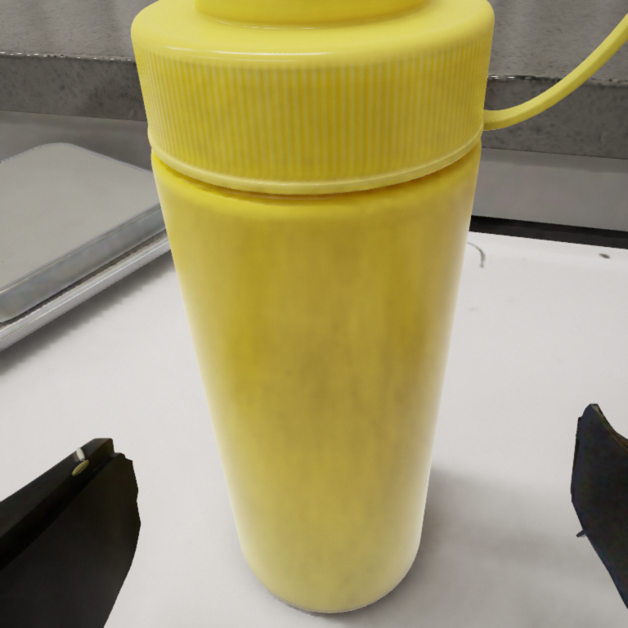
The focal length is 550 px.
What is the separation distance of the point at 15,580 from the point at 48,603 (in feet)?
0.040

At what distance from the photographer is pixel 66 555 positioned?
99mm

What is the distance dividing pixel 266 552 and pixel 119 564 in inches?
1.95

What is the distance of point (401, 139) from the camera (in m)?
0.080

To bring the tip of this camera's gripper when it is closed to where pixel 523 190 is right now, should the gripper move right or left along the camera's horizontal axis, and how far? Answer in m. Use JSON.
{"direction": "right", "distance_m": 0.118}

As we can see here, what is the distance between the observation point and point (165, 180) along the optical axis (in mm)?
94

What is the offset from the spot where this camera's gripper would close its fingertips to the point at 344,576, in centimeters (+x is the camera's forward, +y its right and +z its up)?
(2.8, 0.1, -4.0)

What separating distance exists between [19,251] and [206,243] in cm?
22.7

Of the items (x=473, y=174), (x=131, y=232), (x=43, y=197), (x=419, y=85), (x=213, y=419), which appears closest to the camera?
(x=419, y=85)

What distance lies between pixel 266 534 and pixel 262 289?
86 mm

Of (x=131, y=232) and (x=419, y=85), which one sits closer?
(x=419, y=85)

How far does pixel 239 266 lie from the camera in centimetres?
9.3

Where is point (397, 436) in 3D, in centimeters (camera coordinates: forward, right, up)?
(12.4, 1.9, -2.7)

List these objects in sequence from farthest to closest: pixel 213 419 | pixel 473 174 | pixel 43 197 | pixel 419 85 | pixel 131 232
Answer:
pixel 43 197 → pixel 131 232 → pixel 213 419 → pixel 473 174 → pixel 419 85

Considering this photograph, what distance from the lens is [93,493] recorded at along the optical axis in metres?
0.109

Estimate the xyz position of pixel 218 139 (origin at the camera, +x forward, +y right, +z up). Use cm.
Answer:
(8.1, -1.4, 2.6)

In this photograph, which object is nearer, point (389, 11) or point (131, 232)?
point (389, 11)

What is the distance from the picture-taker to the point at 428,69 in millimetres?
76

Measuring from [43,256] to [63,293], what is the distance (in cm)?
2.1

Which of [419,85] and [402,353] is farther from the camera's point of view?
[402,353]

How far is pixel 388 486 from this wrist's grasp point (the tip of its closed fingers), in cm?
1.5

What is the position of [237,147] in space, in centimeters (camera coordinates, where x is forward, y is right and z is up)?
(8.0, -1.1, 2.4)

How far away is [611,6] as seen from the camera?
39.6cm

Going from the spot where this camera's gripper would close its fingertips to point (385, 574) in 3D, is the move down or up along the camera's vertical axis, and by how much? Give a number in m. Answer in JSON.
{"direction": "down", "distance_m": 0.044}

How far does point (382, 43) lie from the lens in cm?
7.3

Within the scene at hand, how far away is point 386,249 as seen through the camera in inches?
3.54

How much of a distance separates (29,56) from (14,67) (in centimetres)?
1.7
